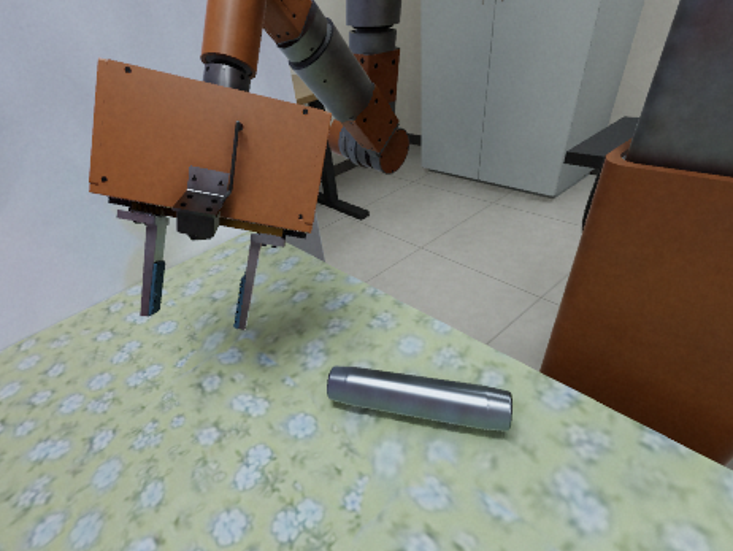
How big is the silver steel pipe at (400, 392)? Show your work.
True span ≈ 13.8 cm
Endpoints: (328, 379), (512, 412)
Span in pixels = sqrt((512 - 328)^2 + (412 - 379)^2) = 187 px
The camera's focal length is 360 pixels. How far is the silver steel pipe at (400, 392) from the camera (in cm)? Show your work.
Depth = focal length * true span / span in pixels = 360 * 13.8 / 187 = 26.6 cm
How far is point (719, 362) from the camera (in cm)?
23.7
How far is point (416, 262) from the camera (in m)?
1.741
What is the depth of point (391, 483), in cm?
26.1
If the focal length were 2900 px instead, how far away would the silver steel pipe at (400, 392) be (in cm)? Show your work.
Depth = focal length * true span / span in pixels = 2900 * 13.8 / 187 = 214.0 cm
